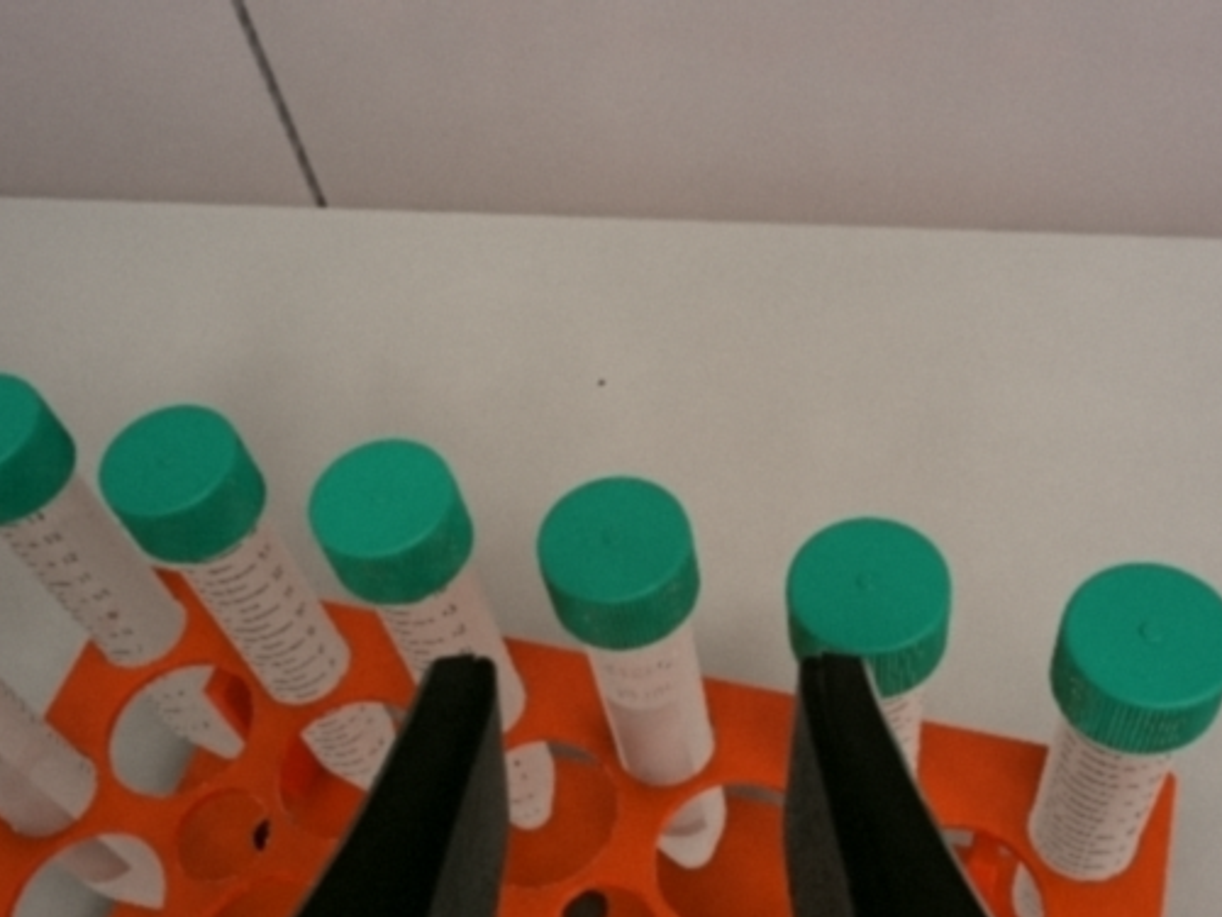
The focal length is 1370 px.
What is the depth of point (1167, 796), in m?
0.23
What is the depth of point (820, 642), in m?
0.18
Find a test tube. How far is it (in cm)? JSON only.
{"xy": [67, 528], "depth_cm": 23.4}
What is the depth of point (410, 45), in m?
0.40
